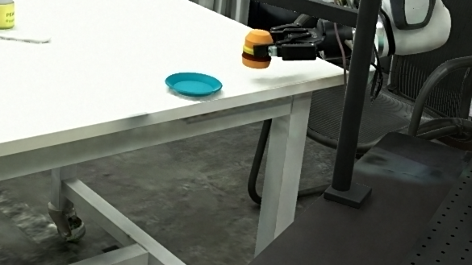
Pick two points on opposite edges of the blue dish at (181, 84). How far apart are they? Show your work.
Real size ≈ 9.5 cm
Edge pixels: (166, 84), (222, 84)
Size in the image = 222 − 166 = 56 px
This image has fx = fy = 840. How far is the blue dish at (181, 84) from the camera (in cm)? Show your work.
Distance from the camera = focal length × real size ÷ size in the image = 840 × 9.5 ÷ 56 = 142.5 cm
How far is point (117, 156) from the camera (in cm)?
294.0
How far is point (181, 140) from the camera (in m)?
3.134
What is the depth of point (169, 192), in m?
2.743
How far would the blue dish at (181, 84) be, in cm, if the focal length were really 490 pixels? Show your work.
Distance from the camera = focal length × real size ÷ size in the image = 490 × 9.5 ÷ 56 = 83.1 cm
